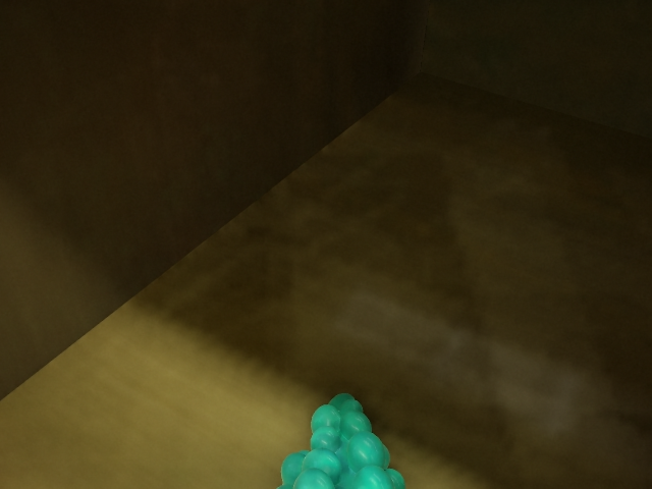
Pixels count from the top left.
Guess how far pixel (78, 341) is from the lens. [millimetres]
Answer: 236
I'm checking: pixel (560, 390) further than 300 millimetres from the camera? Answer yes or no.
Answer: No.
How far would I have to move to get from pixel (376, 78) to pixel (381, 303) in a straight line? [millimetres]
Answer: 177
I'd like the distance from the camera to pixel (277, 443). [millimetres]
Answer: 205
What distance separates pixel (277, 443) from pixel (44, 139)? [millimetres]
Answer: 122
